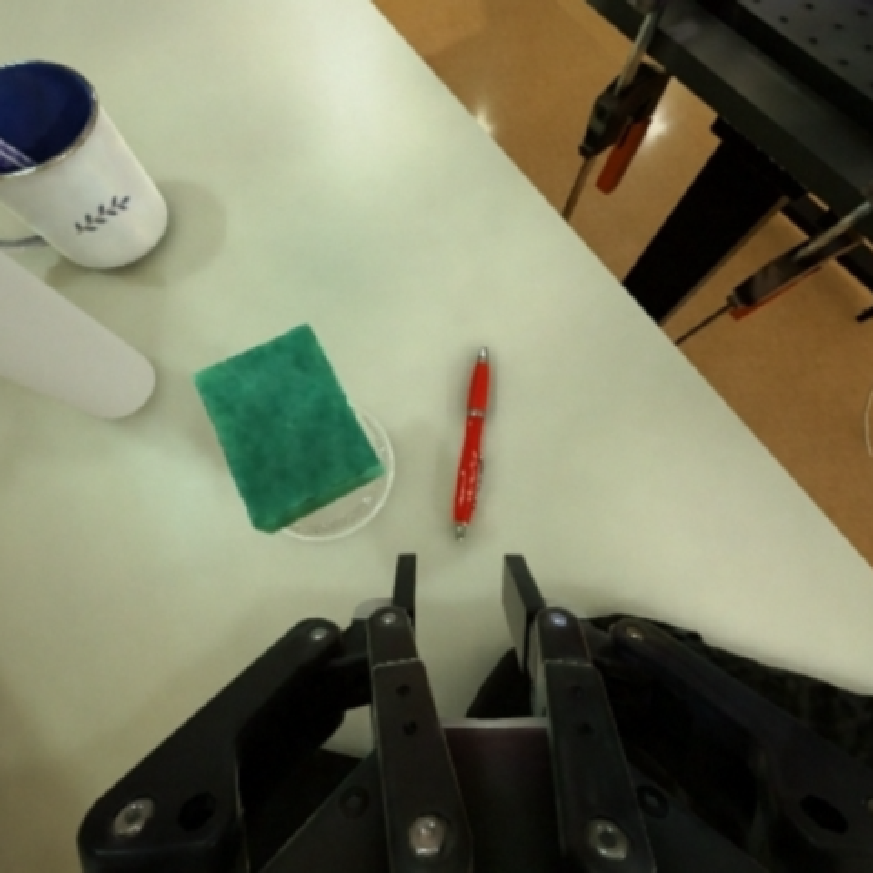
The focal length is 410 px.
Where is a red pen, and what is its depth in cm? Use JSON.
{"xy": [462, 481], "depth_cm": 26.7}
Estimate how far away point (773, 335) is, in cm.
119.3
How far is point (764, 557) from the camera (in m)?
0.268
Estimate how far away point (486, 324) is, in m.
0.314
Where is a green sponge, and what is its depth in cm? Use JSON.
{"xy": [328, 453], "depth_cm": 18.1}
